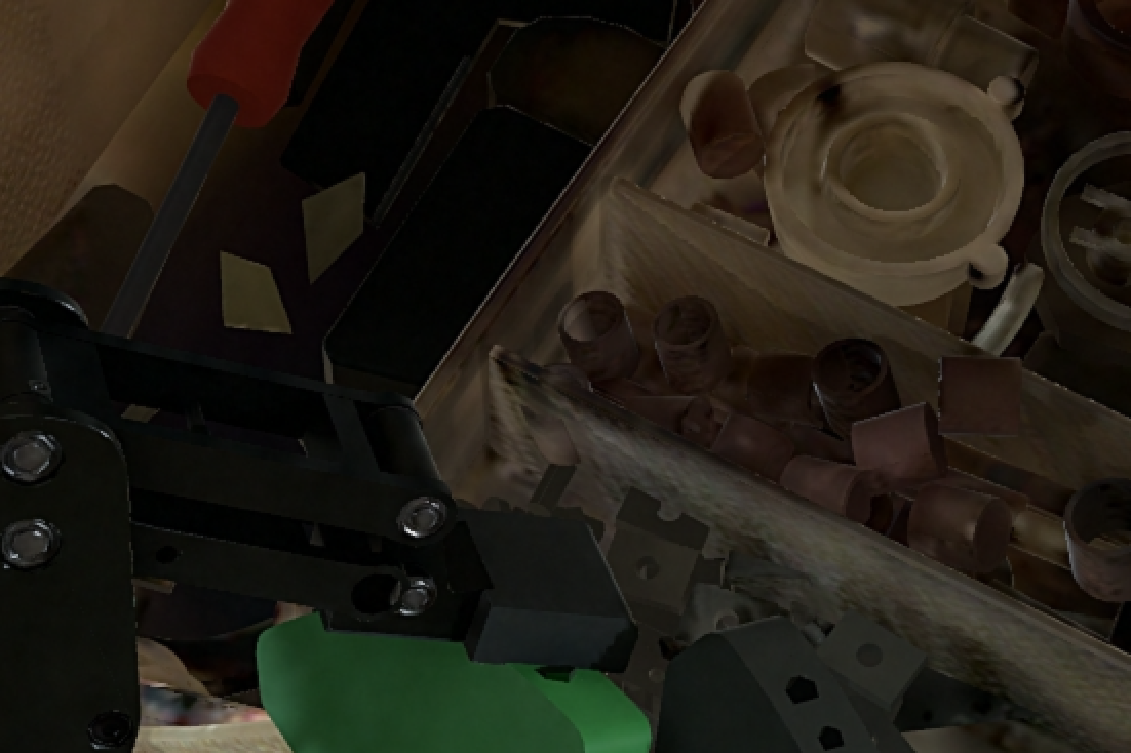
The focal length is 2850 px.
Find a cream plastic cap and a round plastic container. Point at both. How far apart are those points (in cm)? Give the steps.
Cream plastic cap: pixel (932, 197), depth ≈ 47.2 cm
Round plastic container: pixel (1119, 142), depth ≈ 46.8 cm
Difference across the image ≈ 3.1 cm
Depth difference = 47.2 - 46.8 = 0.4 cm
Straight-line distance = sqrt(difference across the image^2 + depth difference^2) = sqrt(3.1^2 + 0.4^2) = 3.1 cm
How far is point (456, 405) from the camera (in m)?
0.451
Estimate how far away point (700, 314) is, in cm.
46.6
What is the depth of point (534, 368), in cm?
44.4
